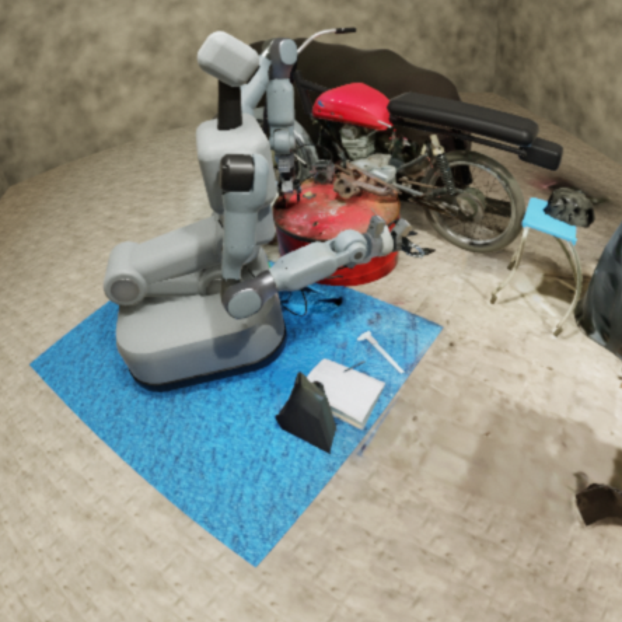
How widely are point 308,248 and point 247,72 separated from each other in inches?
20.60

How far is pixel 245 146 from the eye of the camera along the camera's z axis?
1031 mm

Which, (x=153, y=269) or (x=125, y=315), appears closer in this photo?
(x=153, y=269)

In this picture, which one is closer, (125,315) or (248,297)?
(248,297)

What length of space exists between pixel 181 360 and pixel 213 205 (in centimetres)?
51.2

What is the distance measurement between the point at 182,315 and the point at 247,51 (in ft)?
2.765

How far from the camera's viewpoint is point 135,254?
1309 mm

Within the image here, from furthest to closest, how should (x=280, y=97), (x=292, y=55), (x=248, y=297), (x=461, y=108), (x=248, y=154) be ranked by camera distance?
(x=461, y=108)
(x=280, y=97)
(x=292, y=55)
(x=248, y=297)
(x=248, y=154)

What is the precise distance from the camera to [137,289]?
1.295 meters

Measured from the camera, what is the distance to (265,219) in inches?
49.10

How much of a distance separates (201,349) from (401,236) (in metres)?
0.719

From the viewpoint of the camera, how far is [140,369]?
1297 mm

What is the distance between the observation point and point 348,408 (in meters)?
1.299

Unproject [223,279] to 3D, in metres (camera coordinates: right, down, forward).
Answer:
(-0.239, -0.088, 1.125)

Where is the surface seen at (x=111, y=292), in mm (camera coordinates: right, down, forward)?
(-659, -71, 1271)

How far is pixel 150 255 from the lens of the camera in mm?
1280

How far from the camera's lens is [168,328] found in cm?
129.9
